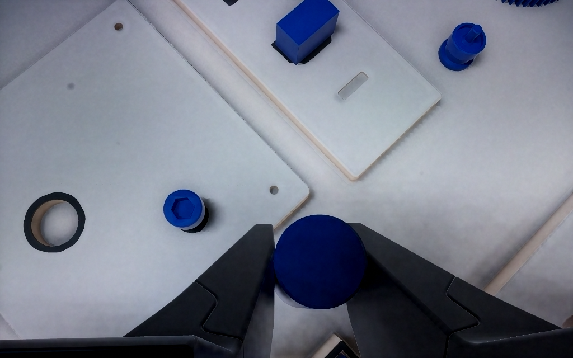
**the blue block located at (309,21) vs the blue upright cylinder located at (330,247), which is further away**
blue block

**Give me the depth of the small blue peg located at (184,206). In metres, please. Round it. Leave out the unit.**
0.16

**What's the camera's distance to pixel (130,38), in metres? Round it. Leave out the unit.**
0.19

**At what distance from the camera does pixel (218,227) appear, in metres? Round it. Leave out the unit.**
0.17

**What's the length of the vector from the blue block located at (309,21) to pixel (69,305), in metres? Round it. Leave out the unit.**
0.13

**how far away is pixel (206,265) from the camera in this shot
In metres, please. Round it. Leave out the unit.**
0.17

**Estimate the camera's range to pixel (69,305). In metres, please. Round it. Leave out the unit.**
0.17

